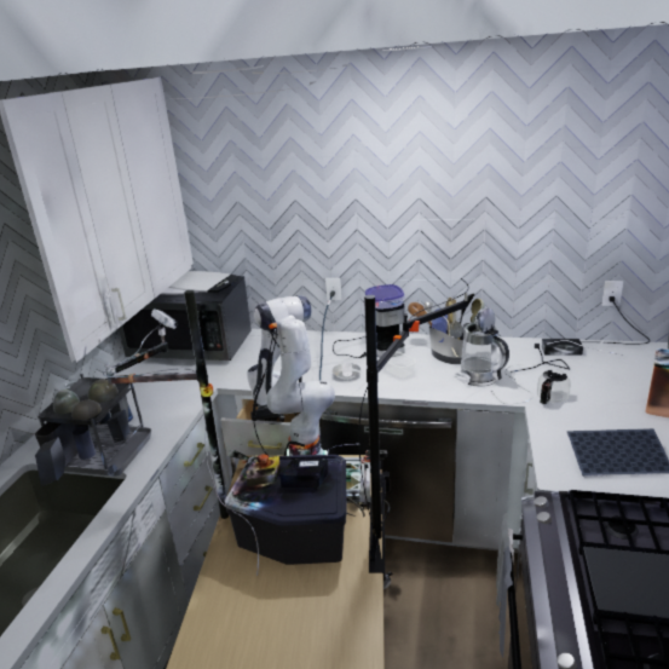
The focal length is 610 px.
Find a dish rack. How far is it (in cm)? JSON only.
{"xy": [107, 460], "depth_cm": 230.3}
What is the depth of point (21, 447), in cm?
246.1
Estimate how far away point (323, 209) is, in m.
2.936
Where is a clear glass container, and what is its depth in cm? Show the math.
Position in the image: (484, 341)
Opposite edges: (485, 308), (485, 381)
Size in the image = 381 - 308 = 73 px
Actual size ≈ 32.1 cm
Depth = focal length * actual size / size in the image = 610 * 32.1 / 73 = 268.2 cm
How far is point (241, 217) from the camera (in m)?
3.054
